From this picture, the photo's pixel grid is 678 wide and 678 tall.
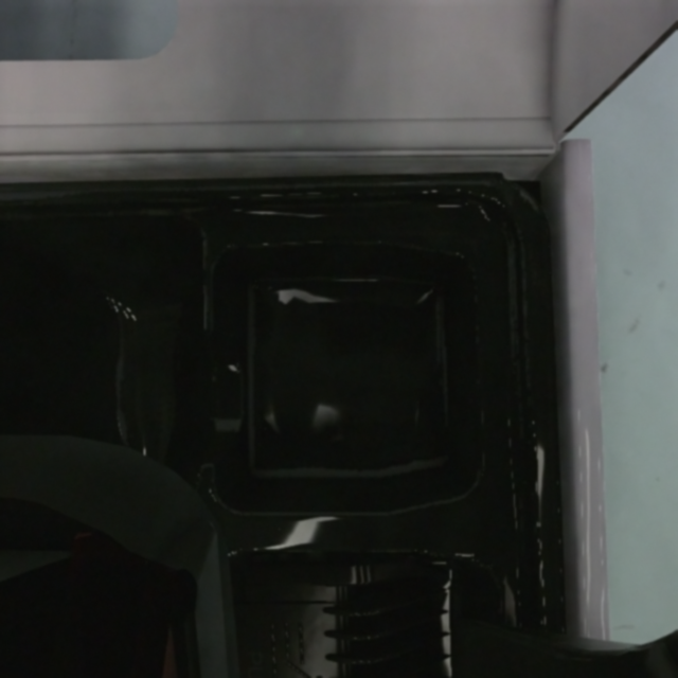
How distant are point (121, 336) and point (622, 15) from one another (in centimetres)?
13.3

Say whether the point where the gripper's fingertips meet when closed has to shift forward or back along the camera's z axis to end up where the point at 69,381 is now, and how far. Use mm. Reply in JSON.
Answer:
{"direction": "forward", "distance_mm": 19}

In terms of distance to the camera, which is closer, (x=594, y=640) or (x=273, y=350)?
(x=594, y=640)

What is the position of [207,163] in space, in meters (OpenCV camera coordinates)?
(-0.027, -0.036, 0.111)

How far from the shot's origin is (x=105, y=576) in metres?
0.02

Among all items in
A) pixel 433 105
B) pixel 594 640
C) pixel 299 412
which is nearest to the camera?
pixel 594 640

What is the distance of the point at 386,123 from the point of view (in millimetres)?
103

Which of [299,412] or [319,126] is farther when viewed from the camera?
[299,412]

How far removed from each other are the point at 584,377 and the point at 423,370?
0.120 feet

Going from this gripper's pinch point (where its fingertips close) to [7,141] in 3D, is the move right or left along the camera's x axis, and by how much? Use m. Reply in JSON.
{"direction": "left", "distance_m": 0.058}

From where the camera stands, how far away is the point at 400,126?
0.10 m

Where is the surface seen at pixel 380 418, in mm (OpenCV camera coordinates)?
(10, 18, 125)

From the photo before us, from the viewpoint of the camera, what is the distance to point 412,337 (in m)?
0.13

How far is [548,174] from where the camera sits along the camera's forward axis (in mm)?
109

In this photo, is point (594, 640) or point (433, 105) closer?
point (594, 640)

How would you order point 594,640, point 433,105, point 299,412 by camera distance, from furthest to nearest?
point 299,412
point 433,105
point 594,640

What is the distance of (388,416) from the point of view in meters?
0.12

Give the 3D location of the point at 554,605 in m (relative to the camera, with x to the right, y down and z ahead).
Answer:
(0.041, 0.050, 0.103)

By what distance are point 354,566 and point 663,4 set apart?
10.9cm

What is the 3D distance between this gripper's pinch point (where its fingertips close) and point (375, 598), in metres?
0.01

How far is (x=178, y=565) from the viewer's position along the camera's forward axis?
0.053ft

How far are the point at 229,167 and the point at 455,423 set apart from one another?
73mm

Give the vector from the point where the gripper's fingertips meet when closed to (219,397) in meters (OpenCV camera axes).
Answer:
(-0.021, -0.047, 0.004)

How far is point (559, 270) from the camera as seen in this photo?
0.340ft

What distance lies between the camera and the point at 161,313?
152mm

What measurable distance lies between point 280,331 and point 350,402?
23 mm

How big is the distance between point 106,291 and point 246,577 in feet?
0.27
